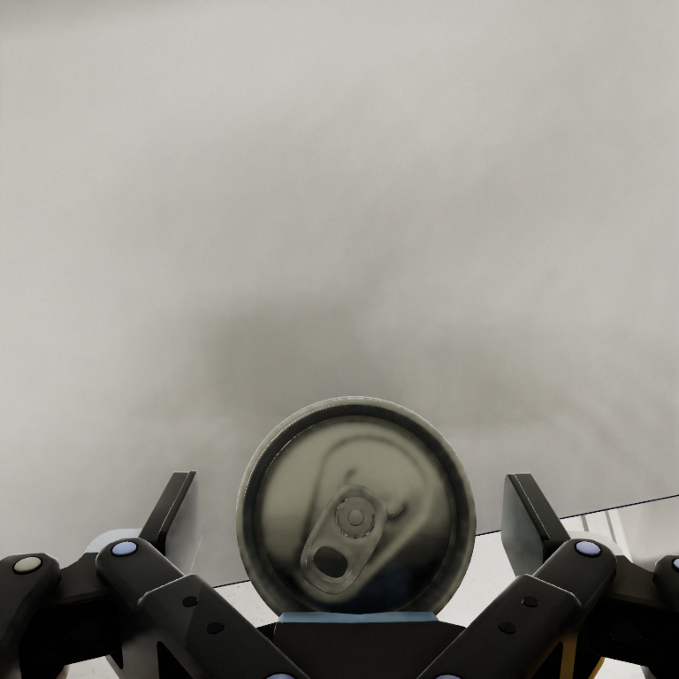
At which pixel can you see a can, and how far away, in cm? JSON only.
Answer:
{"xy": [399, 493], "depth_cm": 15.2}

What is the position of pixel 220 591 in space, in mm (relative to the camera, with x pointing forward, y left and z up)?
(856, 153, -324)

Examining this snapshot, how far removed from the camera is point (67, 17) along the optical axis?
29.7 cm

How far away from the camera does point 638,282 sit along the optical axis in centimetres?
26.8

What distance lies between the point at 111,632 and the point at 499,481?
0.156 meters

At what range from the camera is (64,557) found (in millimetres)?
248

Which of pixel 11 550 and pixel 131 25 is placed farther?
pixel 131 25

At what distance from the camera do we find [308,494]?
5.97 inches

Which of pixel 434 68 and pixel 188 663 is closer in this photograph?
pixel 188 663

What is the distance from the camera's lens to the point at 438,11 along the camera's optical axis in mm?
295

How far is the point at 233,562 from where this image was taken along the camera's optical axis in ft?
0.808

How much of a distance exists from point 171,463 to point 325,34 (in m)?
0.195

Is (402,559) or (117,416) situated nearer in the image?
(402,559)

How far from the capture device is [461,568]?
0.146m

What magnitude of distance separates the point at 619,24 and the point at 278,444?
0.254 metres

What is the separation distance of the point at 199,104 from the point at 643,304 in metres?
0.202

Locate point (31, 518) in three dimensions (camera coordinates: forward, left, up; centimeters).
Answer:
(25.1, 11.6, -6.7)

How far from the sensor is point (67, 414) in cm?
25.9
